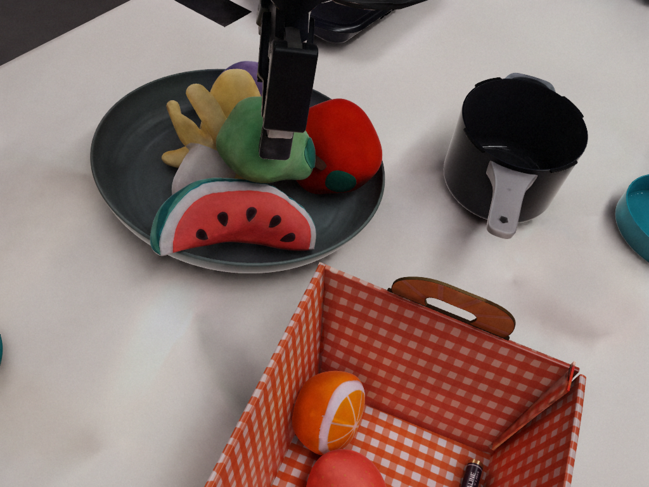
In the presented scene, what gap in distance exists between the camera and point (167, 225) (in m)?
0.528

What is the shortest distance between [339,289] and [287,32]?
0.165 metres

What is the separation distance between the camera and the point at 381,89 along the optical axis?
2.606 ft

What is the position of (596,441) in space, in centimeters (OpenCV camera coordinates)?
(19.9, 14.5, 53.7)

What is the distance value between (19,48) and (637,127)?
167.1 cm

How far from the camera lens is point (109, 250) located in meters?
0.581

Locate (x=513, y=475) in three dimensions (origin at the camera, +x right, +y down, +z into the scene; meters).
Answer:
(0.117, 0.144, 0.455)

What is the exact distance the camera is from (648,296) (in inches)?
25.53

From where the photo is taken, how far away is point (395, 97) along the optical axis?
2.586 feet

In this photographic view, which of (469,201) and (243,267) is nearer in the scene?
(243,267)

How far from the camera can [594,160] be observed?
0.772 m

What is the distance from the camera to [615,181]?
2.474 ft

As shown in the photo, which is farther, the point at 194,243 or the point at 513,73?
the point at 513,73

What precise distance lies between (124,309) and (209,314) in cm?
6.3

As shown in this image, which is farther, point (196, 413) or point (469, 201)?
point (469, 201)

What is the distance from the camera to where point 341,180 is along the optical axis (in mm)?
616

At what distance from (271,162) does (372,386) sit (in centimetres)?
17.9

